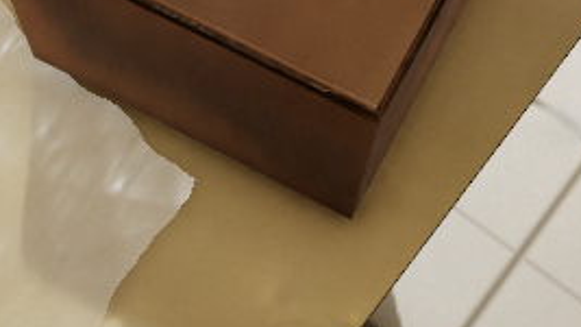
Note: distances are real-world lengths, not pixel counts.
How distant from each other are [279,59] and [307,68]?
0.01 meters

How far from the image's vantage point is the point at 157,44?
1.878 feet

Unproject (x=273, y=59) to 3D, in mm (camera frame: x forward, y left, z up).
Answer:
(525, 9, 52)

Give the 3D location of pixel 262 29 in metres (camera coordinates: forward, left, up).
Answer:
(0.531, 0.014, 0.068)

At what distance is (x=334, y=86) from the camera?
52.1 centimetres

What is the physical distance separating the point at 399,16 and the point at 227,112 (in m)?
0.13

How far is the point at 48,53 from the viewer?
0.67 m

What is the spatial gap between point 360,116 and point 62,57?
0.24 metres

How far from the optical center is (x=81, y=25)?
1.978 feet

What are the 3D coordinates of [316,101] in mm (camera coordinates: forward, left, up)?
(534, -13, 32)

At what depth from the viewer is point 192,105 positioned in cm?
62.6

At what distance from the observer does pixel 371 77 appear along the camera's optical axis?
0.52m

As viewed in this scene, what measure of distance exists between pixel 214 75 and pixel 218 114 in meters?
0.05

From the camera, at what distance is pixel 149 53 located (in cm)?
58.9

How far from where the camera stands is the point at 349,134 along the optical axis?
549 mm

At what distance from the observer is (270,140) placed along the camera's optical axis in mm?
612
